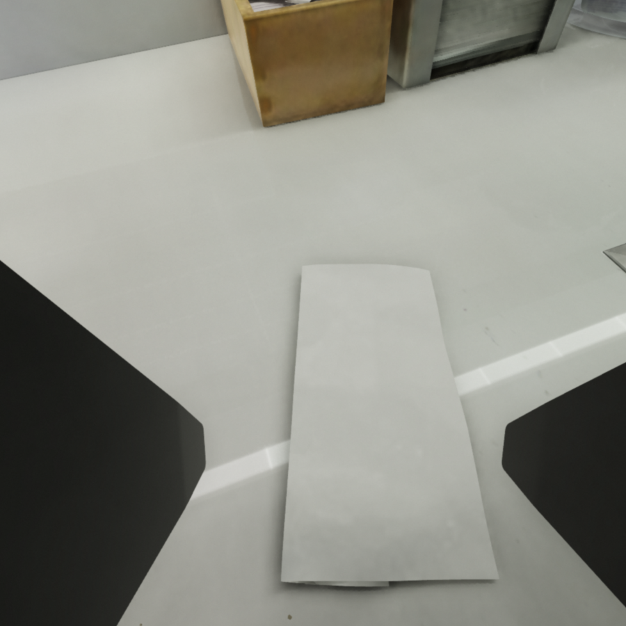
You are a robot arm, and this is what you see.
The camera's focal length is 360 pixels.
**From where this photo was taken, how far away is point (x=34, y=106) (centimeters)? A rough figure will do.**
29 centimeters.

**What's the camera depth reading for point (x=209, y=527) (centimeters)? A rough figure will do.**
12 centimeters.

**Guess how far point (x=96, y=72) is from the lens. (Unit: centimeters) A rough figure will do.**
32 centimeters.

**Length of the straight line joining point (x=34, y=106) and point (x=565, y=219) (centimeters)? A rough figure will do.**
39 centimeters.

**When you look at this photo, can you tell me which of the two, point (x=565, y=219) or point (x=272, y=528), is positioned farther away from the camera that took it?**
Point (x=565, y=219).

**In this picture, how far from the camera is point (x=423, y=390) (centimeters)? A rough figure will do.**
13 centimeters.

